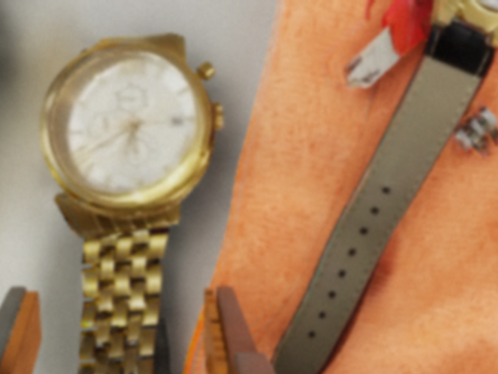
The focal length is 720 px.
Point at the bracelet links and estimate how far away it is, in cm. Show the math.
Location: (473, 123)
Opposite edges: (462, 149), (495, 117)
Size in pixels = √((495 − 462)² + (149 − 117)²) = 46 px
Physical size ≈ 1.3 cm
Distance = focal length × physical size ÷ size in pixels = 720 × 1.3 ÷ 46 = 20.3 cm
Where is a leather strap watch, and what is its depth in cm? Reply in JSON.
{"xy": [399, 172], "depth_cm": 20.3}
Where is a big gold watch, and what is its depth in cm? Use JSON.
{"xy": [161, 125], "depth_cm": 18.8}
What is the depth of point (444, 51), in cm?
19.1
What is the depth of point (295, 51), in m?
0.21
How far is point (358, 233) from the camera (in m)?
0.21
